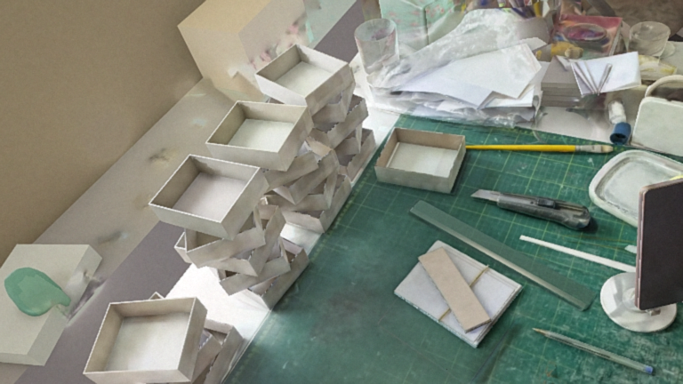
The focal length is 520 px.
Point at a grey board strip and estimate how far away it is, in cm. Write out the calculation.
Location: (437, 272)
Edges: (442, 296), (465, 280)
Apparent size = sqrt((465 - 442)^2 + (296 - 280)^2) = 28 px
Real size: about 4.2 cm
Distance = focal length * real size / apparent size = 520 * 4.2 / 28 = 78.0 cm
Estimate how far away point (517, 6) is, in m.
1.005
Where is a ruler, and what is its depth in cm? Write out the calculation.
Location: (535, 268)
Edges: (413, 206), (590, 301)
Apparent size = sqrt((590 - 413)^2 + (301 - 206)^2) = 201 px
Real size: about 30.1 cm
Distance = focal length * real size / apparent size = 520 * 30.1 / 201 = 77.9 cm
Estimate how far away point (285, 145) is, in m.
0.761
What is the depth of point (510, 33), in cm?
98.4
